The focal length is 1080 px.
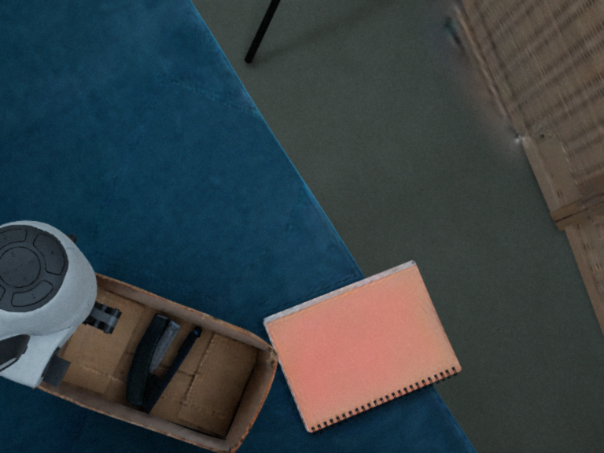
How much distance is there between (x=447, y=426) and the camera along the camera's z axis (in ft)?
4.340

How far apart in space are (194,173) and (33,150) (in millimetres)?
196

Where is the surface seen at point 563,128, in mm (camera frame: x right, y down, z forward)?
(470, -176, 1934)

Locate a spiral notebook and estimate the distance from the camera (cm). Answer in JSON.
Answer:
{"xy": [351, 356], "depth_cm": 131.0}

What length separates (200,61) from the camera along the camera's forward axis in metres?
1.346

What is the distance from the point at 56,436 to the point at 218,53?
0.506 meters

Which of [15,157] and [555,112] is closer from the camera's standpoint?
[15,157]

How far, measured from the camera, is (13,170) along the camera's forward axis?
1297 mm

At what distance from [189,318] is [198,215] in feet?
0.444

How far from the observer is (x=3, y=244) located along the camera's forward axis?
0.823 m

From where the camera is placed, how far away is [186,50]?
4.414 ft

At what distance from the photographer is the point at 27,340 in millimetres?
894

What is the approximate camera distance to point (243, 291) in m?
1.313

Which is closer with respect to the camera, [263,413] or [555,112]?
[263,413]

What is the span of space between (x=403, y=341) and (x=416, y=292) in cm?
6.3

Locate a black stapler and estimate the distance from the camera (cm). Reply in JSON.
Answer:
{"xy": [150, 356], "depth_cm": 125.3}

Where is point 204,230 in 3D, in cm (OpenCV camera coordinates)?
(-11.9, 0.4, 131.7)

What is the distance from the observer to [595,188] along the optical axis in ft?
6.222
